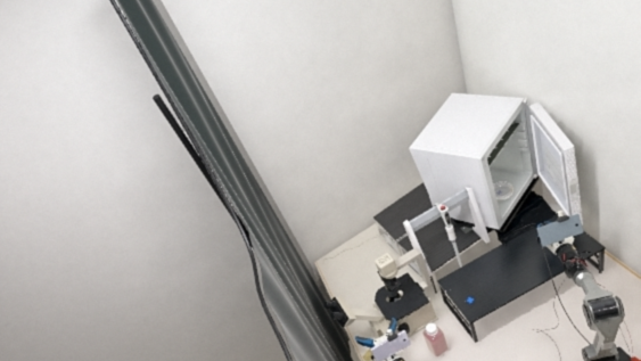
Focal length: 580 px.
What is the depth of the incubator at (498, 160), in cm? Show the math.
Physical span ≈ 57.5 cm
Edges: (417, 168), (574, 154)
Span in pixels = sqrt((574 - 417)^2 + (168 - 154)^2) = 158 px
Depth = focal length * physical span / span in pixels = 580 * 57.5 / 158 = 211.1 cm
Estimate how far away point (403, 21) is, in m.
2.21
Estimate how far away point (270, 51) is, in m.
2.07
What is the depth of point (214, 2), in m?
1.89
